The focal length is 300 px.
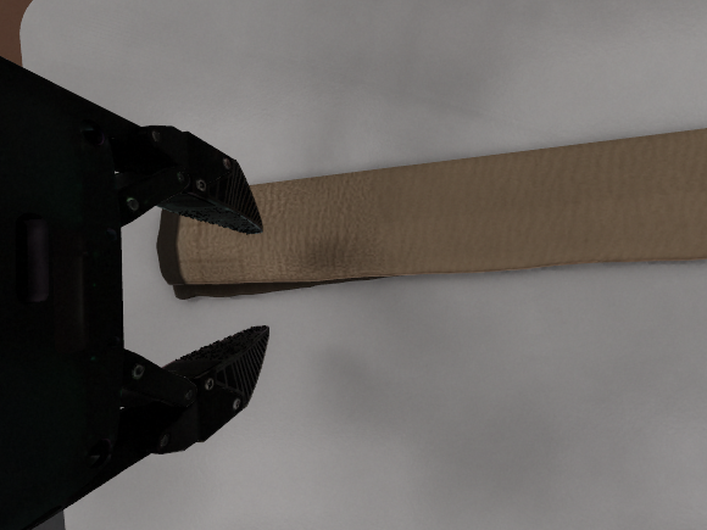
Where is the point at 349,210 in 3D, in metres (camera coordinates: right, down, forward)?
(-0.002, -0.041, 0.224)

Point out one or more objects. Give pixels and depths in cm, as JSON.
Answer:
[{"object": "long beige towel", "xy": [412, 229], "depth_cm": 21.4}]

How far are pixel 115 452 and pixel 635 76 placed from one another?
13.42 inches

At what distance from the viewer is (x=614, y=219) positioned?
0.192 meters

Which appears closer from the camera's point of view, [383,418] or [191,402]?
[191,402]

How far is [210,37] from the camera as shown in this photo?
0.844ft

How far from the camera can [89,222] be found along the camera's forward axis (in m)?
0.067

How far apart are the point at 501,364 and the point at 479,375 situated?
1.8 cm

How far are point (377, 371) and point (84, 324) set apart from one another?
19.5 cm

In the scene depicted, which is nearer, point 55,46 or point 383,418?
point 383,418

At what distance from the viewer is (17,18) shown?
1.239 m

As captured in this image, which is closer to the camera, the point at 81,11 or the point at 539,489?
the point at 539,489

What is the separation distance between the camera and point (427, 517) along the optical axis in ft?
0.739

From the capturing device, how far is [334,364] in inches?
9.36

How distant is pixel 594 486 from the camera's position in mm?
205

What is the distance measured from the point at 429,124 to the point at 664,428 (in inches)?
10.48

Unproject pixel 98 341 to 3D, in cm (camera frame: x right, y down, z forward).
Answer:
(-5.4, 1.6, 6.7)

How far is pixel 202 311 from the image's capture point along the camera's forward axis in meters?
0.258
